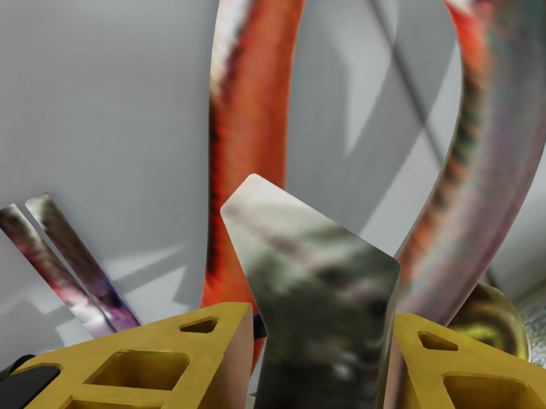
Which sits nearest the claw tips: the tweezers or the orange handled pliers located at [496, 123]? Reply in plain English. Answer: Closest is the orange handled pliers.
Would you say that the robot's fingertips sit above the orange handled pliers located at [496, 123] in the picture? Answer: No.
